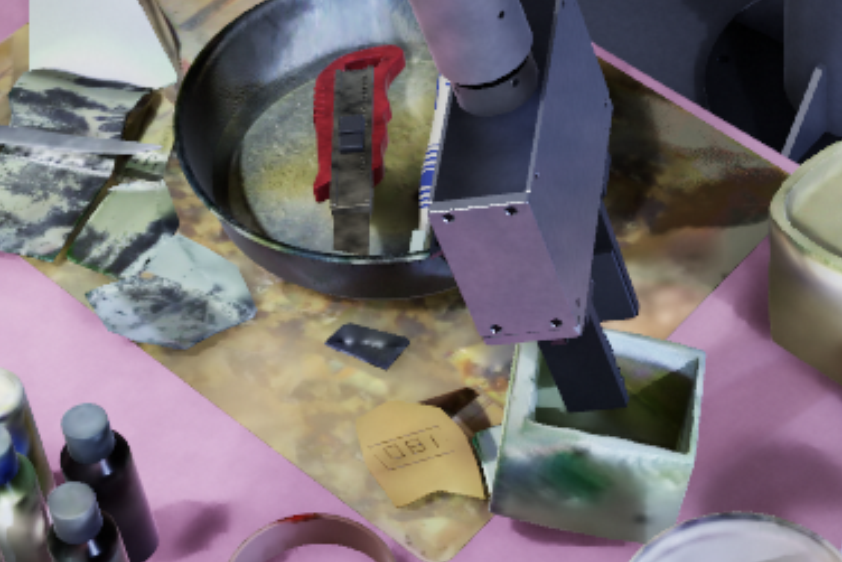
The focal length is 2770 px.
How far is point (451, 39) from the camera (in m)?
1.118
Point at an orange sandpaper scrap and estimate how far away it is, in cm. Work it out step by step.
Pixel: (426, 460)
Opposite edges: (362, 457), (469, 446)
Span in pixels = √((469 - 362)² + (457 - 446)²) = 108 px
Real span ≈ 5.3 cm
Distance from the camera = focal length · real span / span in pixels = 2770 · 5.3 / 108 = 135.9 cm
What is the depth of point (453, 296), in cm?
141.2
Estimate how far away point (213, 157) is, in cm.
146.1
